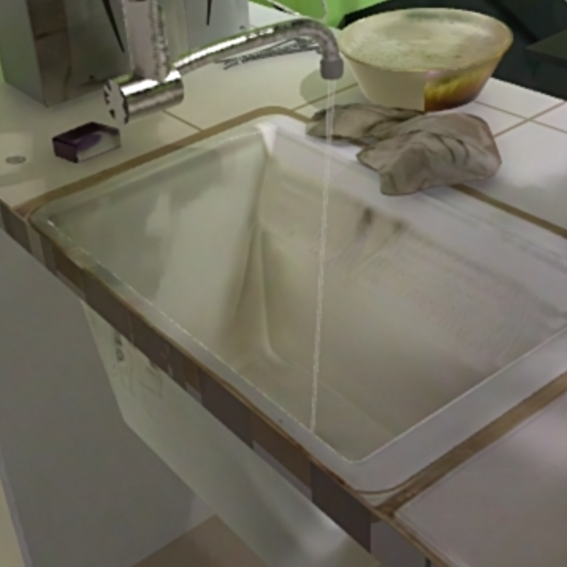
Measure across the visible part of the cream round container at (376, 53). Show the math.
Real size ≈ 16.6 cm
Opposite edges: (345, 60), (500, 60)
Size in the image = 500 - 345 = 155 px
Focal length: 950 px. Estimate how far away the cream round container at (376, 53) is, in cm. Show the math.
Distance = focal length * real size / size in the image = 950 * 16.6 / 155 = 101.7 cm
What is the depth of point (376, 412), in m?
1.00
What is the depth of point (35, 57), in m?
1.15
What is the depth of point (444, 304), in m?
0.88
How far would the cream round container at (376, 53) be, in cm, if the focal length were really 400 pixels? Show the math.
Distance = focal length * real size / size in the image = 400 * 16.6 / 155 = 42.8 cm
